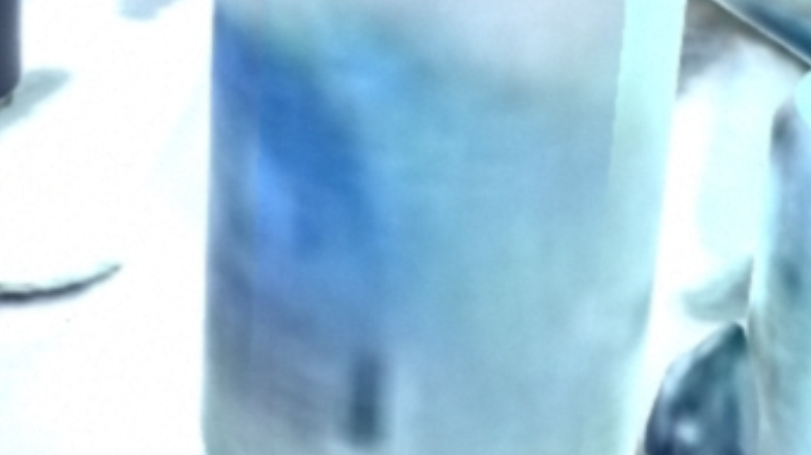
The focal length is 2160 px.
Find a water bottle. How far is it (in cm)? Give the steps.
Pixel: (480, 41)
Opposite edges: (207, 164), (665, 181)
Span in the image = √((665 - 207)² + (181 - 164)²) = 458 px
Physical span ≈ 6.6 cm
Depth = focal length × physical span / span in the image = 2160 × 6.6 / 458 = 31.1 cm
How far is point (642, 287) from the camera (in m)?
0.32
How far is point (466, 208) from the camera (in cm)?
29.5
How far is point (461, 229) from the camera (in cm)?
29.7
